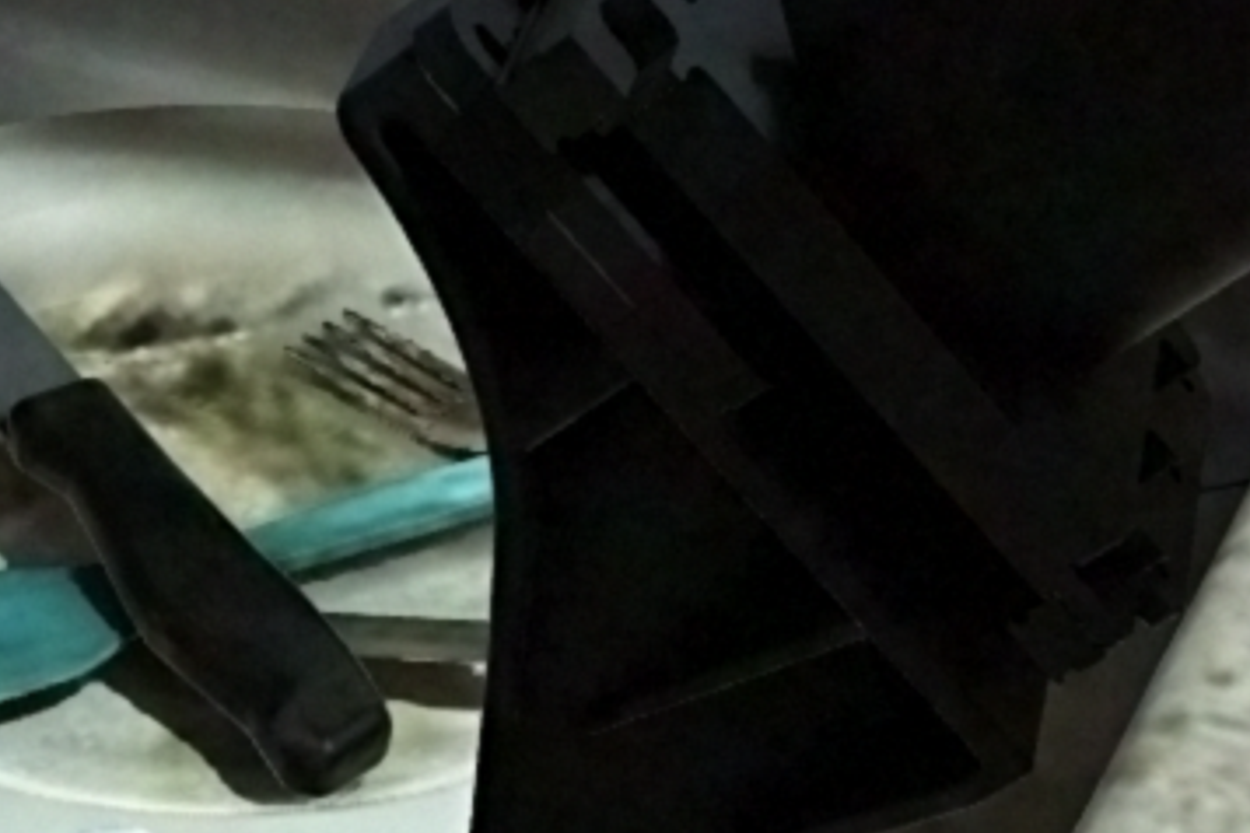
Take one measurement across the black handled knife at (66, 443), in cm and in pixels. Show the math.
Actual size ≈ 2.4 cm
Edge pixels: (31, 477), (118, 396)
Apparent size = √((118 − 31)² + (477 − 396)²) = 119 px
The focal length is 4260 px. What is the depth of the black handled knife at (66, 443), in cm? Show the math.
Distance from the camera = focal length × actual size ÷ apparent size = 4260 × 2.4 ÷ 119 = 85.9 cm
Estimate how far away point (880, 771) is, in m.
0.462
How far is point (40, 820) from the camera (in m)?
0.783
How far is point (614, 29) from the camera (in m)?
0.409
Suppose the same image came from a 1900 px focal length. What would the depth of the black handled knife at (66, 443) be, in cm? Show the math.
Distance from the camera = focal length × actual size ÷ apparent size = 1900 × 2.4 ÷ 119 = 38.3 cm
